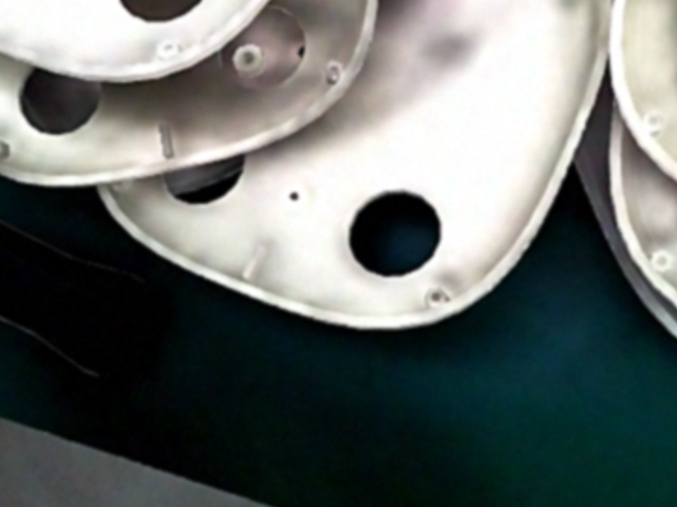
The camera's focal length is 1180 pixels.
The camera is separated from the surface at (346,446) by 0.283 m.
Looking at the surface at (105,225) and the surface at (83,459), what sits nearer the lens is the surface at (105,225).
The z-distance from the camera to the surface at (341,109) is 0.264 m.
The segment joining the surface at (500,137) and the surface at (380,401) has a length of 0.071 m.
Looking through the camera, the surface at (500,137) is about 0.253 m away.
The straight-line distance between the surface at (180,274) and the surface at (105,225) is 0.024 m.
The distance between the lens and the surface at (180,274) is 0.293 m.
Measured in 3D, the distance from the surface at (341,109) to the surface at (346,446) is 0.080 m.
